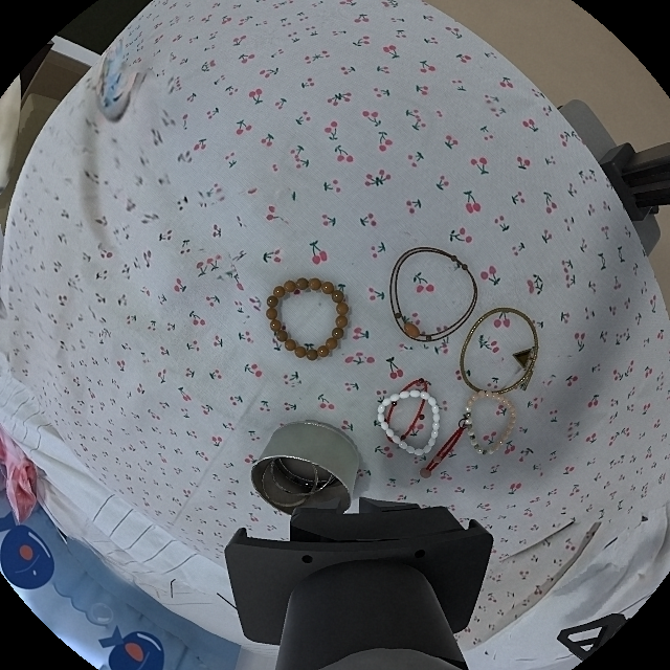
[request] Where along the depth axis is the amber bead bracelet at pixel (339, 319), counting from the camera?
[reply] 8.9in.
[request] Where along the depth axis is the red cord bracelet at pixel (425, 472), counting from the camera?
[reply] 10.0in.
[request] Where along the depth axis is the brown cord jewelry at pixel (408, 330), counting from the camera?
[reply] 8.7in.
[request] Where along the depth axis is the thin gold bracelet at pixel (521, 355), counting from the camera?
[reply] 7.9in.
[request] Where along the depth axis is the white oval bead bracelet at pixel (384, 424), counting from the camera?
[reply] 10.0in.
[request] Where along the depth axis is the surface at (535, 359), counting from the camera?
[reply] 8.0in.
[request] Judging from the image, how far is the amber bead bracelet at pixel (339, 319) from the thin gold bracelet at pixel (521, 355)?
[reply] 6.2in.
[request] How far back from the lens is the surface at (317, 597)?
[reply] 2.4in.
